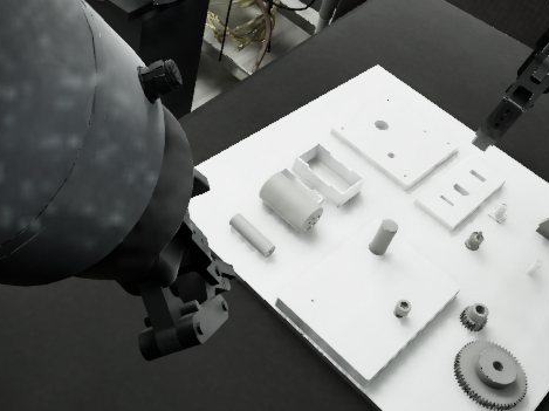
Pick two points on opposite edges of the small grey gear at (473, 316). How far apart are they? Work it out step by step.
Physical size ≈ 2.7 cm
Endpoints: (466, 327), (484, 304)
Size in the image = sqrt((484 - 466)^2 + (327 - 304)^2) = 29 px
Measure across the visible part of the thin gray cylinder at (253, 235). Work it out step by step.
Physical size ≈ 5.2 cm
Endpoints: (232, 216), (272, 253)
Size in the image = sqrt((272 - 232)^2 + (253 - 216)^2) = 54 px
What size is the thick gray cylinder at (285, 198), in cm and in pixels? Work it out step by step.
Physical size ≈ 6.5 cm
Endpoints: (265, 182), (316, 224)
Size in the image = sqrt((316 - 265)^2 + (224 - 182)^2) = 66 px
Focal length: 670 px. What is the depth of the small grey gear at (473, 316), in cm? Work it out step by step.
Depth = focal length * physical size / size in the image = 670 * 2.7 / 29 = 62.4 cm
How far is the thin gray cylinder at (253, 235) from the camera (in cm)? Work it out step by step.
Depth = focal length * physical size / size in the image = 670 * 5.2 / 54 = 64.5 cm
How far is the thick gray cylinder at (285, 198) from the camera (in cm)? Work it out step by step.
Depth = focal length * physical size / size in the image = 670 * 6.5 / 66 = 66.0 cm
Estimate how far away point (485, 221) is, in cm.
71.6
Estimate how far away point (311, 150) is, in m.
0.72
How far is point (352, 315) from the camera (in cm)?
58.9
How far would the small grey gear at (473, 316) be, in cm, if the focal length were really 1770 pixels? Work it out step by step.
Depth = focal length * physical size / size in the image = 1770 * 2.7 / 29 = 164.8 cm
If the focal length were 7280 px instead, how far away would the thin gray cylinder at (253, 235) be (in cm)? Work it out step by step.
Depth = focal length * physical size / size in the image = 7280 * 5.2 / 54 = 701.0 cm
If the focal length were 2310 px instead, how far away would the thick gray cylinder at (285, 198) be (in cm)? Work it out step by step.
Depth = focal length * physical size / size in the image = 2310 * 6.5 / 66 = 227.5 cm
